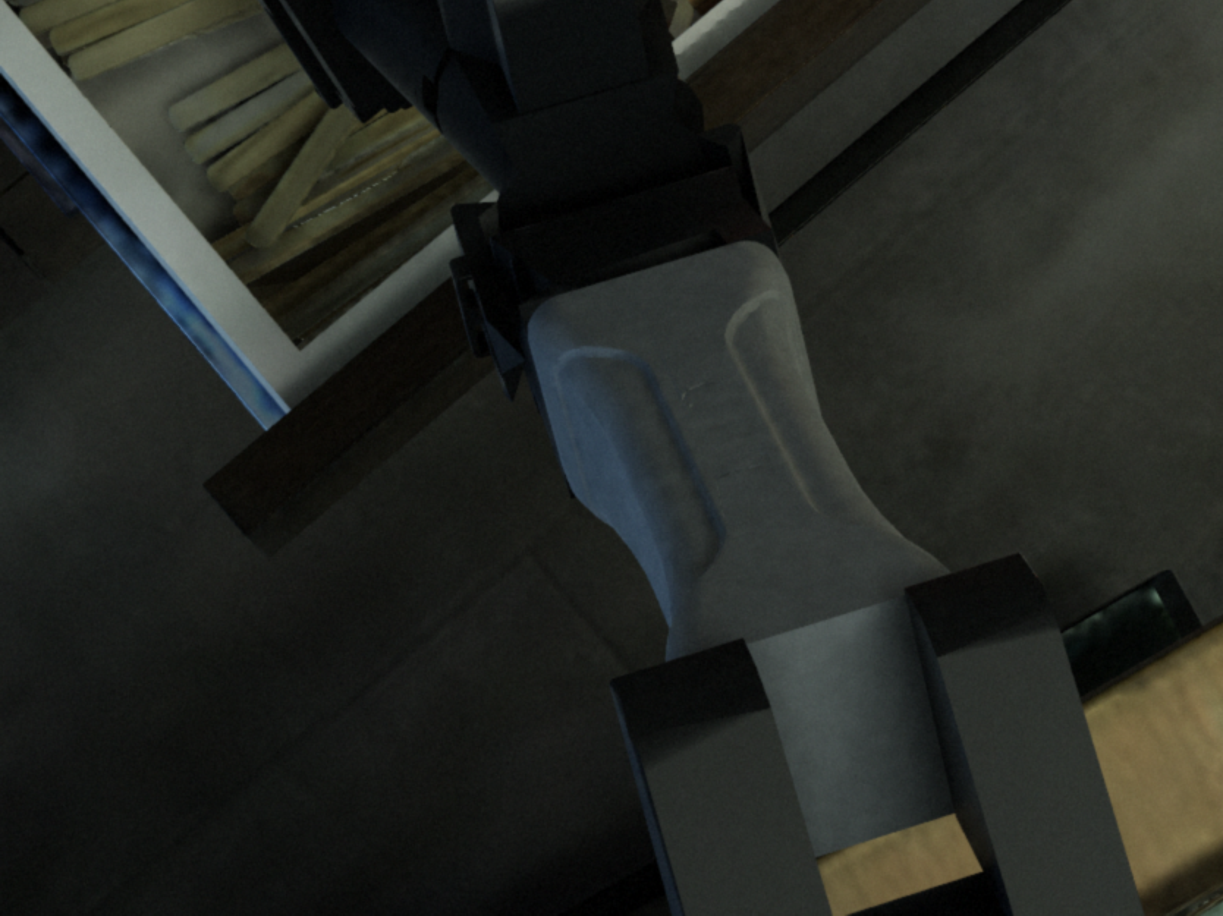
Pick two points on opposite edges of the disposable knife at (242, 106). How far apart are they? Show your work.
Physical size ≈ 3.0 cm
Edge pixels: (222, 76), (274, 155)
Size in pixels = √((274 − 222)² + (155 − 76)²) = 95 px
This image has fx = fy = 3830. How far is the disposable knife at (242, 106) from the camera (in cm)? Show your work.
Depth = focal length × physical size / size in pixels = 3830 × 3.0 / 95 = 120.9 cm
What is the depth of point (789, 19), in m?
1.123
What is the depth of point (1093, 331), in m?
1.948
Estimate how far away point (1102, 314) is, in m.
1.949
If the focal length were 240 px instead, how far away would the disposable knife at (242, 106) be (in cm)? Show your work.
Depth = focal length × physical size / size in pixels = 240 × 3.0 / 95 = 7.6 cm
